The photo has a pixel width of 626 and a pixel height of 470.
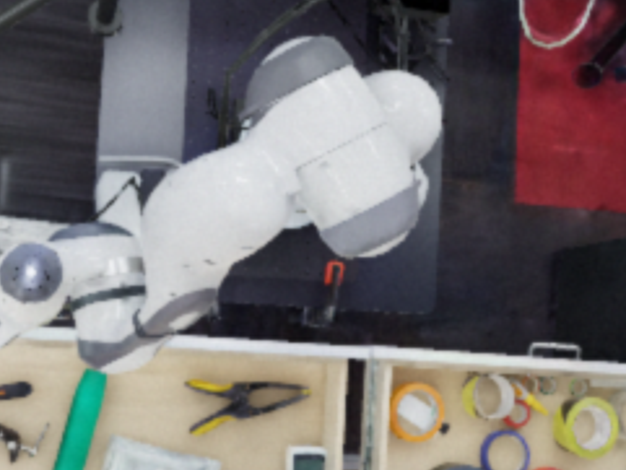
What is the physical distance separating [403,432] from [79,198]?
1.050 m

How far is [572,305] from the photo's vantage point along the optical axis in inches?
98.20

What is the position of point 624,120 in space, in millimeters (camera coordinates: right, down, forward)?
(890, -324, 2741)

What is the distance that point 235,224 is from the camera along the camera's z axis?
35.46 inches

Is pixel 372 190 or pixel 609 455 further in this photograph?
pixel 609 455

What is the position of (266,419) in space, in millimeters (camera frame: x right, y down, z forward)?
(-79, 316, 1633)

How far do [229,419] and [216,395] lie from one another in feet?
0.149

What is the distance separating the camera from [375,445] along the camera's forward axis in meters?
1.624

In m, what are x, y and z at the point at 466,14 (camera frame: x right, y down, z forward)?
(0.417, -0.594, 2.641)

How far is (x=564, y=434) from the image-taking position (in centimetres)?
173.3

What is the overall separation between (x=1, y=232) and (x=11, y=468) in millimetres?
459

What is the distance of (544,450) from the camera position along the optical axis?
1768mm

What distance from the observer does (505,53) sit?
8.730 feet

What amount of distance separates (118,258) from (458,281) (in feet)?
5.018

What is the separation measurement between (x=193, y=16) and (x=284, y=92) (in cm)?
77.9

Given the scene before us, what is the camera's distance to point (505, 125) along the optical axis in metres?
2.637

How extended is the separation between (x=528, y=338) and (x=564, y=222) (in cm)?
34.5

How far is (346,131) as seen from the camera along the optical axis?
35.20 inches

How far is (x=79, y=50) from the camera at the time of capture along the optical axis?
7.710 feet
